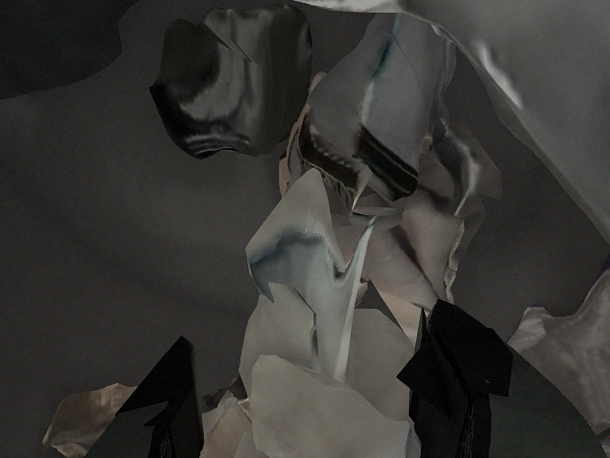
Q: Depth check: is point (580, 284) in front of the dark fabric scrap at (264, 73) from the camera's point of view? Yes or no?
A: No
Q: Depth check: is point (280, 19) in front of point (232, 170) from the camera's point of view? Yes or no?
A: Yes
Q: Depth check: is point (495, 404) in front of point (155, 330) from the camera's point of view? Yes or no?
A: Yes
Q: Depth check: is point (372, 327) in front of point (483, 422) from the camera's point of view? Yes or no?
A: No
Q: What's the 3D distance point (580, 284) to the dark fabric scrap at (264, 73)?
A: The distance is about 16.1 centimetres.
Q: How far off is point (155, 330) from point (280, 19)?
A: I'd say 15.4 centimetres.
